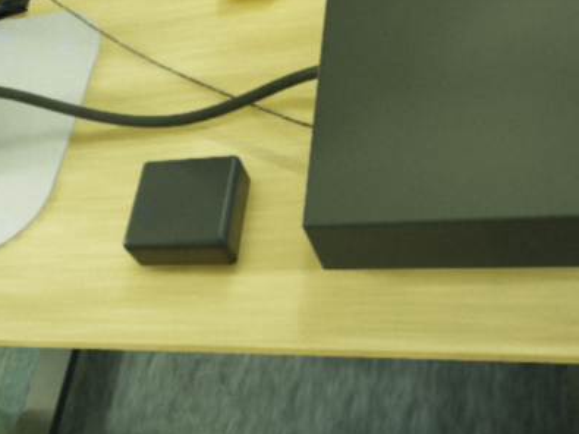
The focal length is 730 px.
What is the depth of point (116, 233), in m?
0.86
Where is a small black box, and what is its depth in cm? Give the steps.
Location: (164, 217)
Edge pixels: (132, 211), (246, 211)
Size in pixels = 246 - 132 = 114 px
Real size ≈ 12.5 cm
Depth = focal length × real size / size in pixels = 730 × 12.5 / 114 = 80.0 cm
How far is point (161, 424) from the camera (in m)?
1.50
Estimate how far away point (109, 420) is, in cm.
154.2
